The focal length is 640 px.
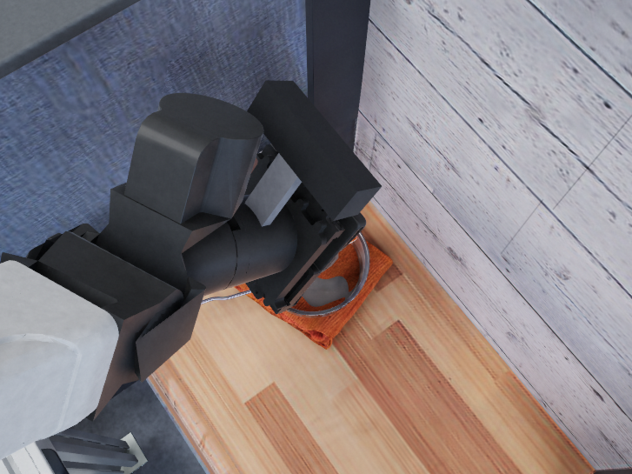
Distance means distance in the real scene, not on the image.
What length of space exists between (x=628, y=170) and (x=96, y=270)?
249mm

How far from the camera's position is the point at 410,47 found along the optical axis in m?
0.384

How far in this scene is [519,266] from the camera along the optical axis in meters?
0.428

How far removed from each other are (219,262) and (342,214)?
7.8cm

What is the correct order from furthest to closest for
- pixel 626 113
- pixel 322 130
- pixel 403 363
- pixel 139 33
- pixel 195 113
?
pixel 403 363, pixel 139 33, pixel 322 130, pixel 195 113, pixel 626 113

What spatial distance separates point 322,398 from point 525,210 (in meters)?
0.253

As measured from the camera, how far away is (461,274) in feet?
1.717

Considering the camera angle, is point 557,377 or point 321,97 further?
point 557,377

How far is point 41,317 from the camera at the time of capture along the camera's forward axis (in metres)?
0.253

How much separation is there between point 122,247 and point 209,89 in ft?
0.931

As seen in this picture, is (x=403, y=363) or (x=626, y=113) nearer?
(x=626, y=113)

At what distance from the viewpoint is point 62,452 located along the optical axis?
0.689 meters

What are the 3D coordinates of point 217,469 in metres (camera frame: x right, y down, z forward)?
(-0.081, 0.191, 0.524)

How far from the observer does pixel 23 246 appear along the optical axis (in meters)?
0.595

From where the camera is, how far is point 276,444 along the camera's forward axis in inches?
20.88

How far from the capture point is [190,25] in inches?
19.79

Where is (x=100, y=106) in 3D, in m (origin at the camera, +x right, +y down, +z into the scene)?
(-0.173, -0.105, 0.510)

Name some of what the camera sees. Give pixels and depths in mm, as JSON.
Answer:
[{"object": "silver metal pan", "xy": [325, 292], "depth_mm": 568}]
